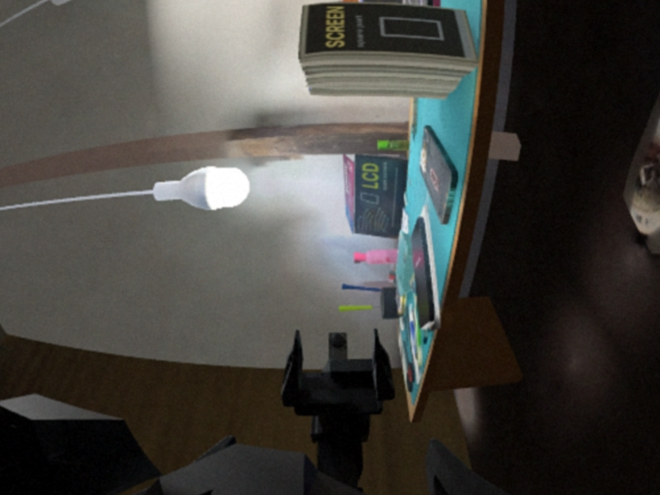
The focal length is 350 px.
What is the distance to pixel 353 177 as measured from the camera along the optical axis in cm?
70.8

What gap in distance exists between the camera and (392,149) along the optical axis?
647mm

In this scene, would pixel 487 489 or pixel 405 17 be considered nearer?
pixel 487 489

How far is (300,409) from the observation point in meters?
0.374

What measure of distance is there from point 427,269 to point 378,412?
0.205 metres

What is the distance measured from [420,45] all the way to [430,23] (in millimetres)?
35

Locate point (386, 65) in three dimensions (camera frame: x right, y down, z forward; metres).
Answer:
(0.051, -0.170, 0.296)

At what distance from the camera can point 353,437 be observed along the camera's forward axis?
0.404 metres

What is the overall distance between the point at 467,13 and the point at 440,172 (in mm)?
190

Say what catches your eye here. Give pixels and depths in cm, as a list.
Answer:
- screen packet [433,32]: 27.7 cm
- dark grey phone [444,199]: 39.2 cm
- teal work mat [444,112]: 39.6 cm
- lcd screen box [346,172]: 73.0 cm

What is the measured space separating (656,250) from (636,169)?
0.097m

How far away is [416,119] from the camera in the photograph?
544 millimetres

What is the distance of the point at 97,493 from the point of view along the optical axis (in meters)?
0.012

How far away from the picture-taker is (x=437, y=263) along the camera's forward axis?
1.491ft

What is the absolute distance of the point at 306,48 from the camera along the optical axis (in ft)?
0.910

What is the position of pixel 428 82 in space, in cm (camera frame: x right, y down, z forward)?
(10.3, -17.5, 33.5)

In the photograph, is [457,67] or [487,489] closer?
[487,489]

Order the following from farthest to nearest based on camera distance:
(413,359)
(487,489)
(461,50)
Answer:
1. (413,359)
2. (461,50)
3. (487,489)
